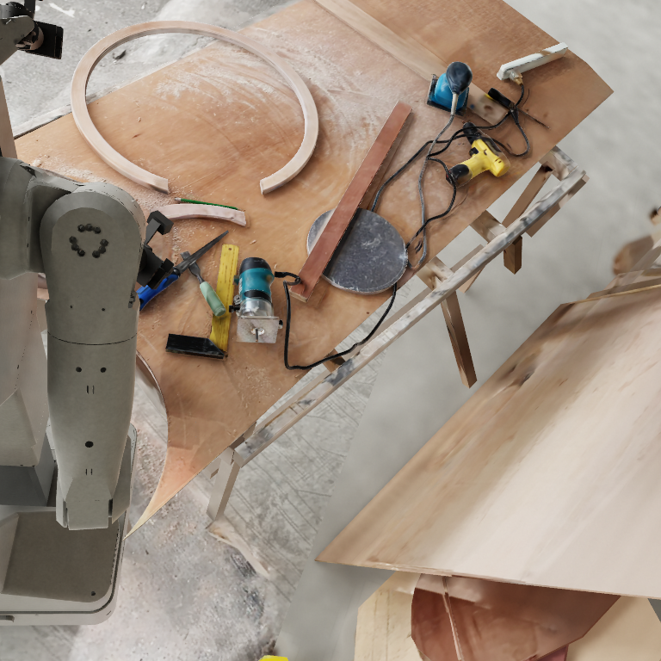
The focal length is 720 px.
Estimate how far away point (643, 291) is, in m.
2.59
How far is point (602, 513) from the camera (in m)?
1.58
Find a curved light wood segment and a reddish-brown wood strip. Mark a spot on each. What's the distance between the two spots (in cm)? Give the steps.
Curved light wood segment: at (200, 214), depth ≈ 169.3 cm
Reddish-brown wood strip: at (333, 225), depth ≈ 178.2 cm
Offset across the image ≈ 30.4 cm
Depth offset = 178.2 - 169.3 = 8.9 cm
Straight-line distance = √(offset across the image² + depth offset²) = √(30.4² + 8.9²) = 31.7 cm
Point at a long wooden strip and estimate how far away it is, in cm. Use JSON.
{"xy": [377, 34], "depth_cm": 222.8}
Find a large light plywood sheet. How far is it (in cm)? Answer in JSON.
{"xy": [617, 496], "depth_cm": 160.7}
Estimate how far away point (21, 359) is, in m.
1.19
